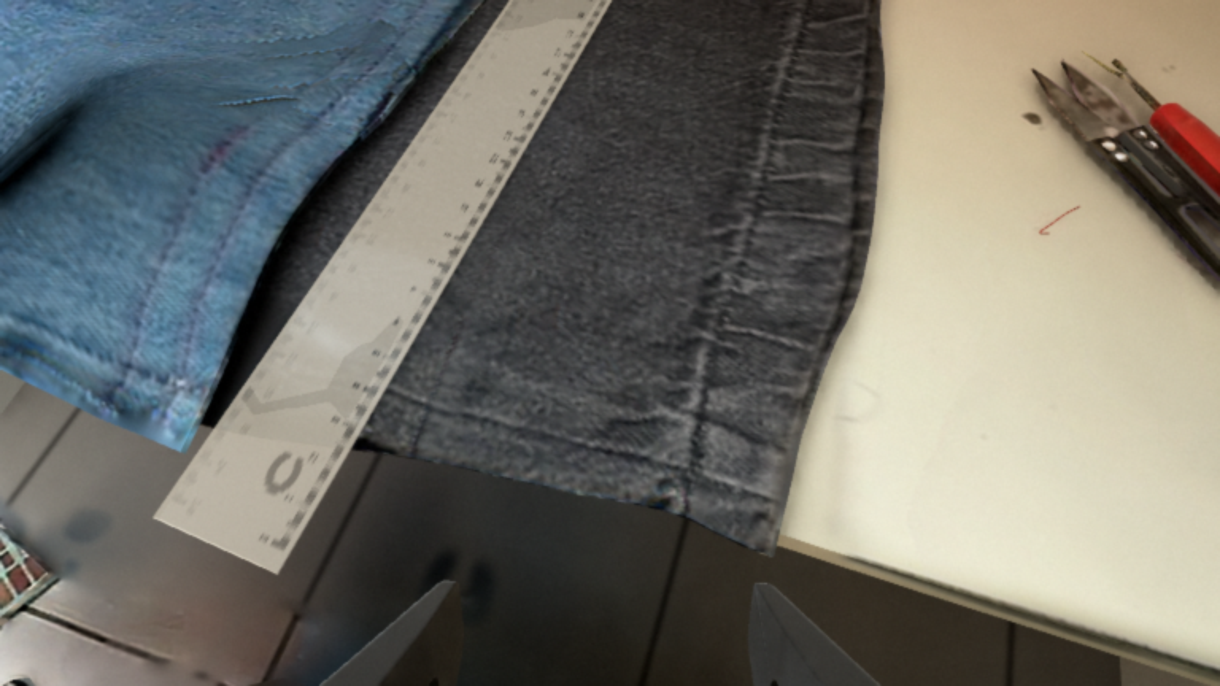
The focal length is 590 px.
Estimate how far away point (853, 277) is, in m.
0.172
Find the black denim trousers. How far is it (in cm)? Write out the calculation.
Pixel: (683, 169)
Edge pixels: (499, 195), (860, 287)
Apparent size = sqrt((860 - 499)^2 + (287 - 195)^2) = 373 px
Real size ≈ 11.0 cm
Distance from the camera = focal length * real size / apparent size = 590 * 11.0 / 373 = 17.4 cm
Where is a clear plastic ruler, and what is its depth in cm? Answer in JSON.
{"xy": [375, 308], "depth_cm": 16.0}
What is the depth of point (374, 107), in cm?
18.5
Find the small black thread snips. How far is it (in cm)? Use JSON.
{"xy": [1088, 119], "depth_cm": 19.9}
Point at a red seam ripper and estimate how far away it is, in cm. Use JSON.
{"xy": [1198, 151], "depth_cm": 18.8}
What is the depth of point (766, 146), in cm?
19.0
